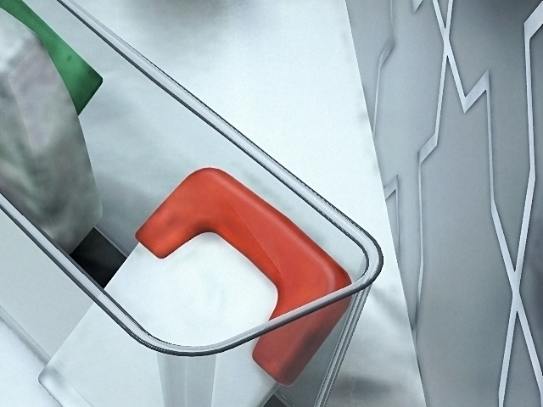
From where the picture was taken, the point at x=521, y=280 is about 0.42 meters away.
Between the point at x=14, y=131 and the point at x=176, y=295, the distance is 0.06 meters.
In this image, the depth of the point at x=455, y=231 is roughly 0.50 meters.
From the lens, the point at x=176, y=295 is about 0.54 meters away.
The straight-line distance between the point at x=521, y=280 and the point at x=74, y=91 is 0.19 meters.
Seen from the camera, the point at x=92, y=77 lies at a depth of 0.57 meters.
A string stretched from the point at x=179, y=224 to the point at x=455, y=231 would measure 0.08 meters.
